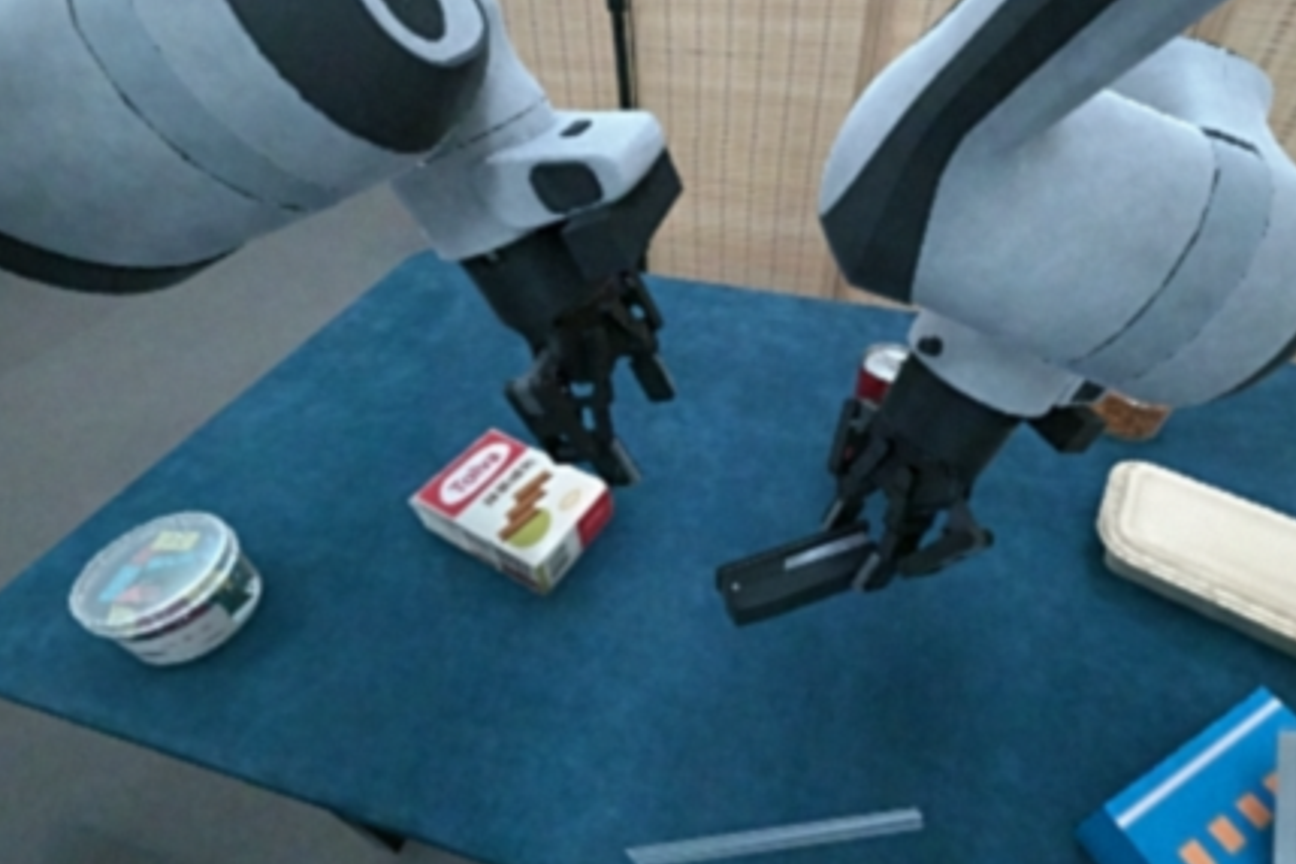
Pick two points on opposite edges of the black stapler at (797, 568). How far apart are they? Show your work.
True size ≈ 4.1 cm
Endpoints: (789, 544), (809, 603)
Apparent size = √((809 − 789)² + (603 − 544)²) = 62 px
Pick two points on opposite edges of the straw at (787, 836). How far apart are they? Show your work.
True size ≈ 18.8 cm
Endpoints: (634, 858), (921, 817)
Apparent size = √((921 − 634)² + (858 − 817)²) = 290 px
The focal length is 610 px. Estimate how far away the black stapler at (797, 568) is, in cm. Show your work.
Depth = focal length × true size ÷ apparent size = 610 × 4.1 ÷ 62 = 40.3 cm
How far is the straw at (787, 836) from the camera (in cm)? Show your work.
Depth = focal length × true size ÷ apparent size = 610 × 18.8 ÷ 290 = 39.5 cm
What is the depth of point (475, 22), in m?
0.228
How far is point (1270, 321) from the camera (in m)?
0.195
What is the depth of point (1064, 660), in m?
0.497
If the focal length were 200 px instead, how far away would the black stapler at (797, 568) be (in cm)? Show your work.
Depth = focal length × true size ÷ apparent size = 200 × 4.1 ÷ 62 = 13.2 cm
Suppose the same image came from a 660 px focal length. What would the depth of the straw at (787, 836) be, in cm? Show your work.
Depth = focal length × true size ÷ apparent size = 660 × 18.8 ÷ 290 = 42.8 cm
